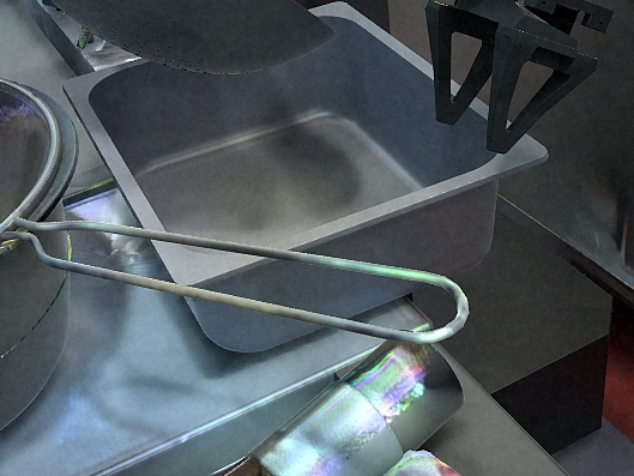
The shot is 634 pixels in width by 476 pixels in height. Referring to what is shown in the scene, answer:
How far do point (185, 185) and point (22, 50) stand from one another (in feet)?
1.662

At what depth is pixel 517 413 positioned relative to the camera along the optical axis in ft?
4.673

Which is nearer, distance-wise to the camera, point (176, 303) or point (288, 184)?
point (176, 303)

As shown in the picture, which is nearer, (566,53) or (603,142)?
(566,53)

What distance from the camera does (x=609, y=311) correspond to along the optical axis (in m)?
1.477

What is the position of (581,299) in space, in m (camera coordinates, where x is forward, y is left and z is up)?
(1.506, -0.415, -0.096)

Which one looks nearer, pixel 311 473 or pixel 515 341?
pixel 311 473

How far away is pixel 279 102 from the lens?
0.895m

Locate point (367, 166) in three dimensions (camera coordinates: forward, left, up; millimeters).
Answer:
(837, -44, 63)

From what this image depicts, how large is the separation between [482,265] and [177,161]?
83.9 cm

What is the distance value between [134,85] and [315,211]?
195 millimetres

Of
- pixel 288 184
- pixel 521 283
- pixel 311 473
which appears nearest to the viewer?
pixel 311 473

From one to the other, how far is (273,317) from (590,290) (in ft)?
3.274

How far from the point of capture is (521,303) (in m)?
1.513

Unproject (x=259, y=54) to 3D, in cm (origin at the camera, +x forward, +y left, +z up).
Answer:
(63.5, 3.8, 12.1)

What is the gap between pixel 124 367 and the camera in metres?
0.669

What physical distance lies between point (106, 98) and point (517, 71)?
1.278 feet

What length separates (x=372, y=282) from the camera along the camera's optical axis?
0.656m

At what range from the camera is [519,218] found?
1.766 m

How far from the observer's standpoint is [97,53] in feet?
3.530

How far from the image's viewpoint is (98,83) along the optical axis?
0.805 m

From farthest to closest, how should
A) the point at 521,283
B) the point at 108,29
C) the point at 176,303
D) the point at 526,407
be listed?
the point at 521,283
the point at 526,407
the point at 176,303
the point at 108,29

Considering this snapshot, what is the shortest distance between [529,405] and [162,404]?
90.9cm
